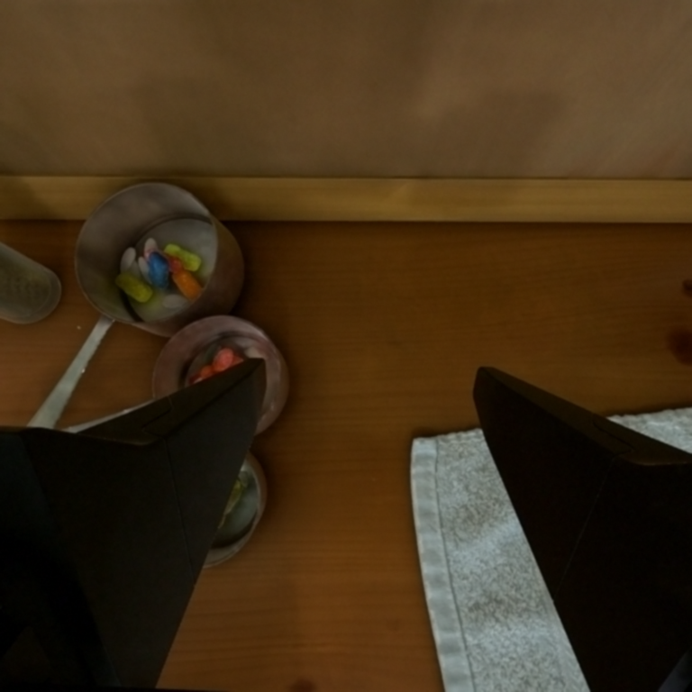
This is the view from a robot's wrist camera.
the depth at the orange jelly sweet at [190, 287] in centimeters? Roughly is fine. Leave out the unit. 23
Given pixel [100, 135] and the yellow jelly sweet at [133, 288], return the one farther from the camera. yellow jelly sweet at [133, 288]
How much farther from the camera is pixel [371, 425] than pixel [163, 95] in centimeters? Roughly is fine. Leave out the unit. 5
